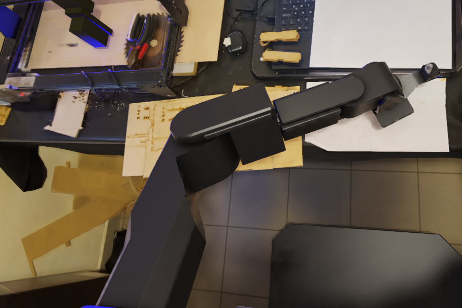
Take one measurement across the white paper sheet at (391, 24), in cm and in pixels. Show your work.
True span: about 30.2 cm
Edge pixels: (313, 24), (451, 24)
Span in the image = 451 - 313 = 138 px
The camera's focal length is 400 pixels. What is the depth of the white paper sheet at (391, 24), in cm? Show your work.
Depth = focal length * true span / span in the image = 400 * 30.2 / 138 = 87.5 cm
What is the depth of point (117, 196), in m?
1.69
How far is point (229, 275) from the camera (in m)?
1.64
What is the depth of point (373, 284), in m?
1.26
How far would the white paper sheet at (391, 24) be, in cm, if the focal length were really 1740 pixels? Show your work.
Depth = focal length * true span / span in the image = 1740 * 30.2 / 138 = 380.8 cm
